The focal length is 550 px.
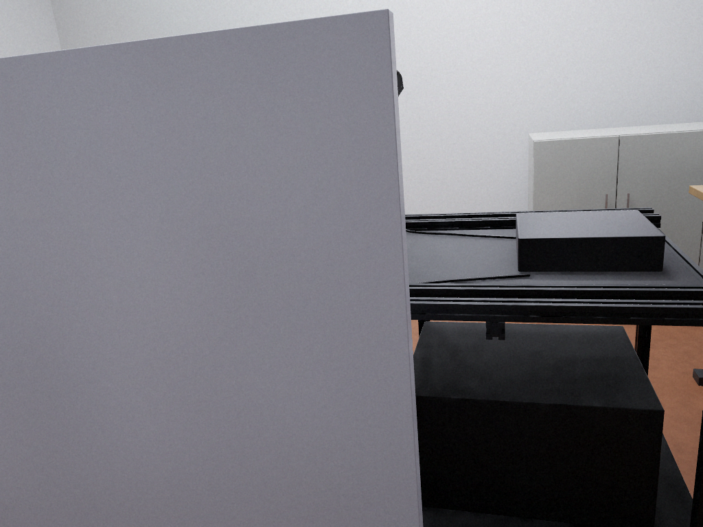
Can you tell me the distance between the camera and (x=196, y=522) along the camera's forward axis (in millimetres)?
776

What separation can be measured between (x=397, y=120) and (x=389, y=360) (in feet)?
0.873

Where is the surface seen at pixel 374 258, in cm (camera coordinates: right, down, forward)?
(2.5, -0.6, 59.8)

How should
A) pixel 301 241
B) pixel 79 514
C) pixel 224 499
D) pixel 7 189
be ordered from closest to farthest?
pixel 301 241 < pixel 7 189 < pixel 224 499 < pixel 79 514

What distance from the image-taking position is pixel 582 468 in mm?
1100

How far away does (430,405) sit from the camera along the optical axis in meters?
1.147

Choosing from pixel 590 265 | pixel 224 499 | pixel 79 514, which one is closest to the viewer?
pixel 224 499

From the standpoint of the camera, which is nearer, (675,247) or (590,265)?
(590,265)

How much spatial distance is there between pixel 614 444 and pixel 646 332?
0.467 m

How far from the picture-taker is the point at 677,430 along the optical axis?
5.942 ft

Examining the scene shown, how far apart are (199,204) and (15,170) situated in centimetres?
24.2

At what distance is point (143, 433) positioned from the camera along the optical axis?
74.8 centimetres

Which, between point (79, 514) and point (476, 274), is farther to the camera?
point (476, 274)

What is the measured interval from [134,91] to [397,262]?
1.125 ft

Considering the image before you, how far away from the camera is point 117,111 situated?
615mm

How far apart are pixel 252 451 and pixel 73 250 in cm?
34.0

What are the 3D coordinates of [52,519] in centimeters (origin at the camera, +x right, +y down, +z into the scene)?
(-45.6, 39.1, 84.2)

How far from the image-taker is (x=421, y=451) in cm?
118.5

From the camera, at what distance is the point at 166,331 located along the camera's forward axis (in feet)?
2.261

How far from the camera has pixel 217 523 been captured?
767mm

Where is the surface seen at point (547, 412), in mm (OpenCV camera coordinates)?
(385, 293, 1084)

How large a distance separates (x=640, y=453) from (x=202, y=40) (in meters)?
1.046

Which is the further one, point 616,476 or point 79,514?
point 616,476
